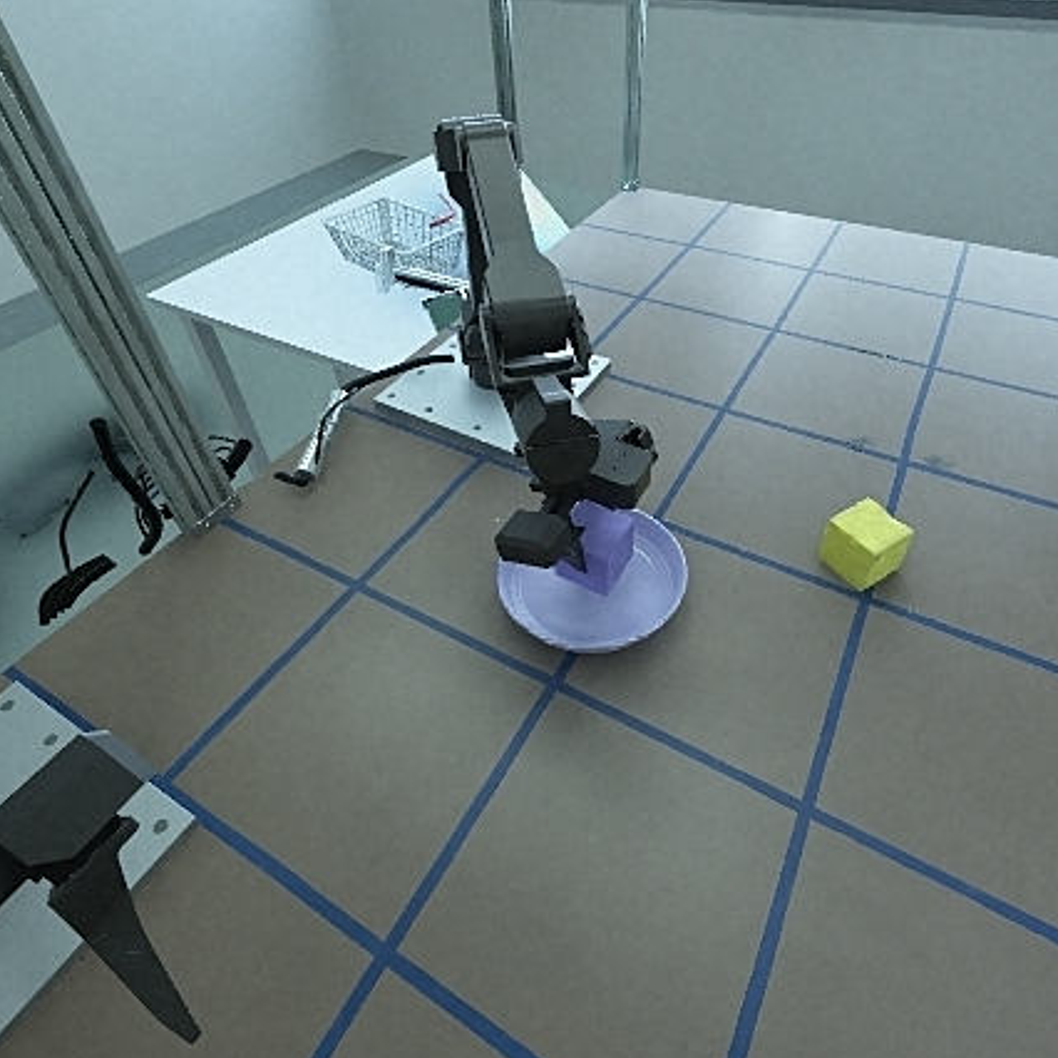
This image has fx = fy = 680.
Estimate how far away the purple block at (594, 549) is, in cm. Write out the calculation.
Actual span ≈ 8.0 cm
Endpoints: (580, 585), (611, 511)
Span in pixels = √((611 - 580)² + (585 - 511)²) = 80 px
Distance from the camera = focal length · actual span / span in pixels = 680 · 8.0 / 80 = 68.0 cm
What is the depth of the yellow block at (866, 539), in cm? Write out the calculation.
Actual span ≈ 8.1 cm
Endpoints: (839, 574), (887, 514)
Span in pixels = √((887 - 839)² + (574 - 514)²) = 77 px
Distance from the camera = focal length · actual span / span in pixels = 680 · 8.1 / 77 = 71.5 cm
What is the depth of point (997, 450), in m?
0.88
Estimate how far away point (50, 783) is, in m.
0.22
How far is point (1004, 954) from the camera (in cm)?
48.1
